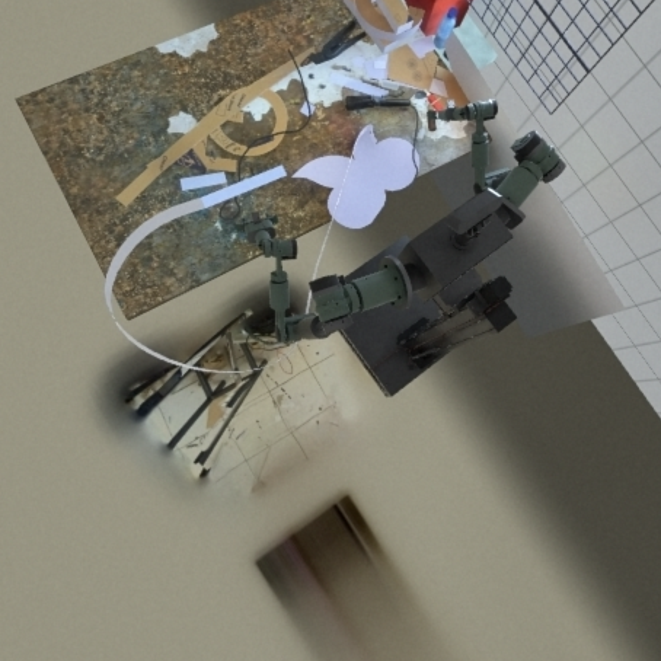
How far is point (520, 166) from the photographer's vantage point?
5.345ft

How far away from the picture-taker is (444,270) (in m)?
1.50

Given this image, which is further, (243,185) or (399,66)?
(399,66)

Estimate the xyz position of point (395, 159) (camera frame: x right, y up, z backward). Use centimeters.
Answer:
(27.5, 72.9, -225.1)

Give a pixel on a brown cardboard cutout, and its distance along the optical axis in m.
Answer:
[197,163], 2.176 m

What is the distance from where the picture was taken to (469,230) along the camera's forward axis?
136.8cm

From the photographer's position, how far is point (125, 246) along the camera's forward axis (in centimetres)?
195.9

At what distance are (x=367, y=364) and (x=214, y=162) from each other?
1096mm

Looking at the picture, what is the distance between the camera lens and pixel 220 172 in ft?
7.15

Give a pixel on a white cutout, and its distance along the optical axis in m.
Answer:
(354, 208), 2.204 m

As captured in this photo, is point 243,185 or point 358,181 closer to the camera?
point 243,185

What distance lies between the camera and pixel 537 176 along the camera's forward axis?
5.284 feet

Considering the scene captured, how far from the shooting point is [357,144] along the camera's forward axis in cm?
224.6

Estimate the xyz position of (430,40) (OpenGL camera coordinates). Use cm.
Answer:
(44.9, 131.2, -234.9)

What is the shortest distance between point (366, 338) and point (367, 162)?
78.8cm

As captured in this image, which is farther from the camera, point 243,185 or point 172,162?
point 172,162

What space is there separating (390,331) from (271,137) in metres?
1.00

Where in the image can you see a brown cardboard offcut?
(406, 66)

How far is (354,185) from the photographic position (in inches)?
87.34

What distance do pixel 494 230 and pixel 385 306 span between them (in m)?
1.03
